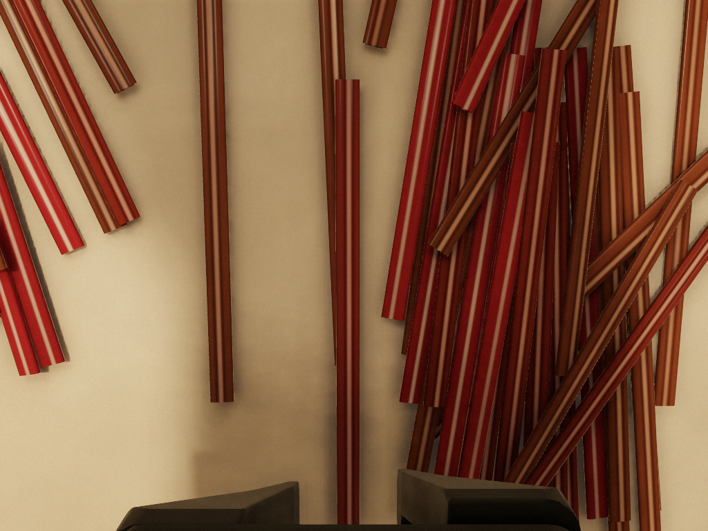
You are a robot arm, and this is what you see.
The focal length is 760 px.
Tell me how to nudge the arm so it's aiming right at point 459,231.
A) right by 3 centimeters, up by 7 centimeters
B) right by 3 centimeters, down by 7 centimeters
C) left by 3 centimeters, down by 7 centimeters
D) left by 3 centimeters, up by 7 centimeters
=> A) right by 3 centimeters, up by 7 centimeters
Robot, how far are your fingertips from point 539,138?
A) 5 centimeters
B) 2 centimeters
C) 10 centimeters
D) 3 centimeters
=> C) 10 centimeters
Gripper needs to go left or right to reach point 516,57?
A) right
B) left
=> A) right
